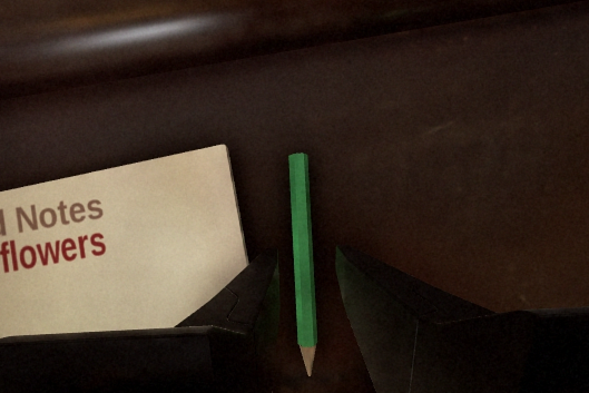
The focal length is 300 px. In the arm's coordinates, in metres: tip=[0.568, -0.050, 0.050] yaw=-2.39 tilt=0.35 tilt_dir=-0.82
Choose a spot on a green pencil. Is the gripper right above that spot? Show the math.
Green pencil: at (297, 168)
Going straight down, the gripper lands at: (304, 256)
Gap right in the picture ≈ 0.000 m
Gap up in the picture ≈ 0.035 m
Picture right, in the arm's axes = (cos(yaw), sin(yaw)) = (cos(-2.39), sin(-2.39)) = (-0.731, -0.683)
Picture up, in the arm's axes = (-sin(yaw), cos(yaw)) = (0.683, -0.731)
Move = gap right × picture right + gap up × picture up = 0.000 × (-0.731, -0.683) + 0.035 × (0.683, -0.731) = (0.024, -0.026) m
Goal = tip + move = (0.568, -0.050) + (0.024, -0.026) = (0.592, -0.076) m
Length of the move = √(0.024² + (-0.026)²) = 0.035 m
Lined up (within 0.02 m)? 0.035 ≥ 0.02, so no
